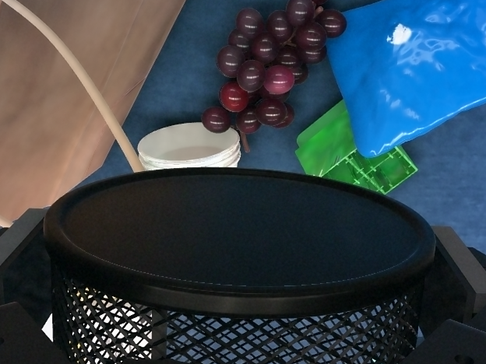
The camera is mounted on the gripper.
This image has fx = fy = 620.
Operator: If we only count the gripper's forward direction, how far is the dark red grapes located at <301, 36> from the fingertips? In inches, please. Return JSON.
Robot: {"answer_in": 11.9}
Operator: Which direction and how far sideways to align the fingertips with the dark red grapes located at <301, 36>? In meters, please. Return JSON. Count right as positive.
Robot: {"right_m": 0.034}
